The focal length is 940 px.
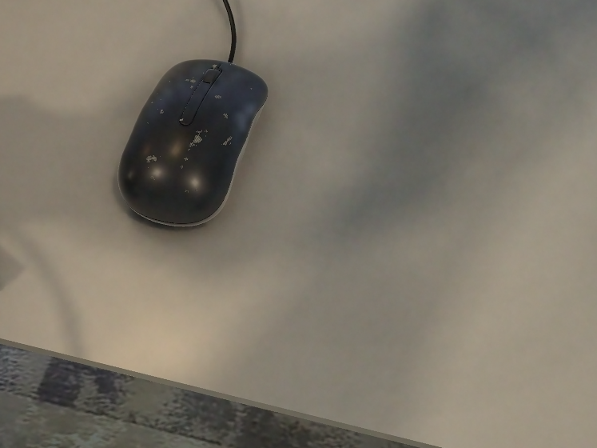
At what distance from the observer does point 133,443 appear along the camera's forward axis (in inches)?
60.60

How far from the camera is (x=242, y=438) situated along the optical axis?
154.1 centimetres

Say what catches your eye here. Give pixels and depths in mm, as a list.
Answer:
- black computer mouse (208,142): 505 mm

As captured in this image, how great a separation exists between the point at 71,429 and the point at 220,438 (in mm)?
242

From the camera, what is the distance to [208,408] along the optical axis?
156.8 cm

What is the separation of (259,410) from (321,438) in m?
0.114

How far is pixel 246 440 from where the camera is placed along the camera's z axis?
60.60 inches

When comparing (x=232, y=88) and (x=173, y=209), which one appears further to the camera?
(x=232, y=88)

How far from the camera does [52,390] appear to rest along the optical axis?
1.587 m

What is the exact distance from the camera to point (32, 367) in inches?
63.33

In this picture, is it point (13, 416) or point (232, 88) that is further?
point (13, 416)

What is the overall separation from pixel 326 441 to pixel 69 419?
42.0cm

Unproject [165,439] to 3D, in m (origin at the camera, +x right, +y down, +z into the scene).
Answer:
(-0.214, 0.348, 1.542)

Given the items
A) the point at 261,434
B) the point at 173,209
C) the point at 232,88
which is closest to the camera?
the point at 173,209

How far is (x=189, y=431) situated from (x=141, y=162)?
3.654ft

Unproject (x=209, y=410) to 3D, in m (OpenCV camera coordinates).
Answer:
(-0.146, 0.307, 1.566)

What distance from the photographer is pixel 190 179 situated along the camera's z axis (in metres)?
0.496

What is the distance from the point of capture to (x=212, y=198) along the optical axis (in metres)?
0.500
